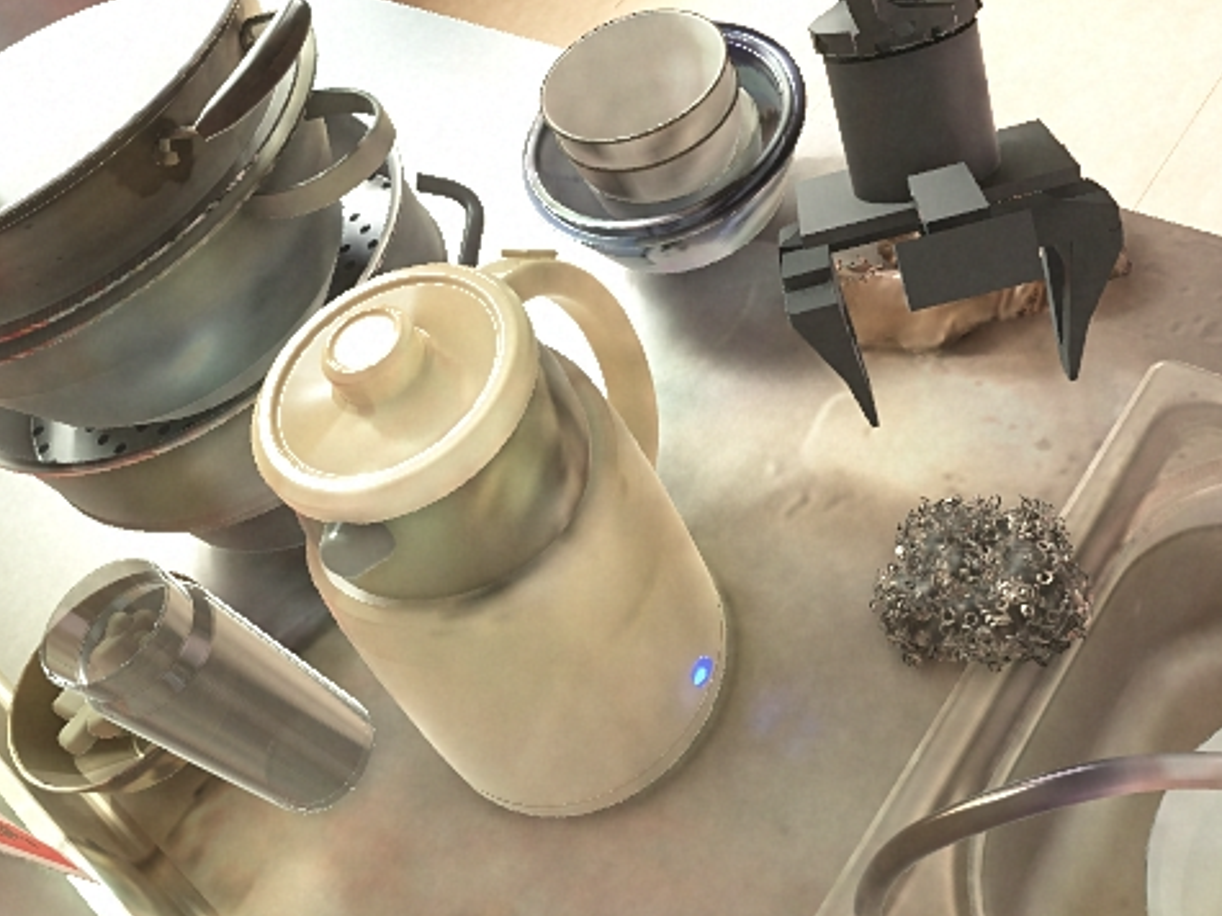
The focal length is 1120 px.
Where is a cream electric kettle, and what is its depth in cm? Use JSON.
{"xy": [410, 441], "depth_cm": 38.3}
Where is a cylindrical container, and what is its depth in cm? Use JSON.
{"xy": [240, 734], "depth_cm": 50.2}
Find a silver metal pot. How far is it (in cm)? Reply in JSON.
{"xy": [109, 21], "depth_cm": 61.2}
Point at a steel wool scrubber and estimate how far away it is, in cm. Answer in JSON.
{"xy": [955, 557], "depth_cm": 52.0}
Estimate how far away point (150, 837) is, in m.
0.593
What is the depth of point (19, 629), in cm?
70.6
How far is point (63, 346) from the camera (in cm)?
49.4
